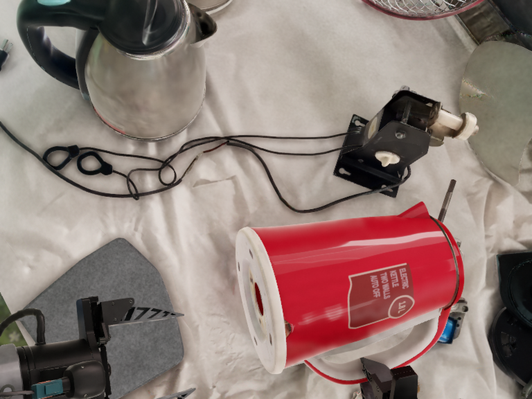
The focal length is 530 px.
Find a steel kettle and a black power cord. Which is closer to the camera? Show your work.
Steel kettle: at (152, 87), depth ≈ 62.8 cm
Black power cord: at (3, 127), depth ≈ 73.6 cm
Comparison: 62.8 < 73.6
Answer: steel kettle
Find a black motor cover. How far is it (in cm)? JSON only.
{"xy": [522, 351], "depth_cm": 78.9}
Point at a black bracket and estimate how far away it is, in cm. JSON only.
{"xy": [429, 125], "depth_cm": 67.4}
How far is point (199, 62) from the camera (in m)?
0.66
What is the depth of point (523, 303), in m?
0.81
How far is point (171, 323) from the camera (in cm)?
71.2
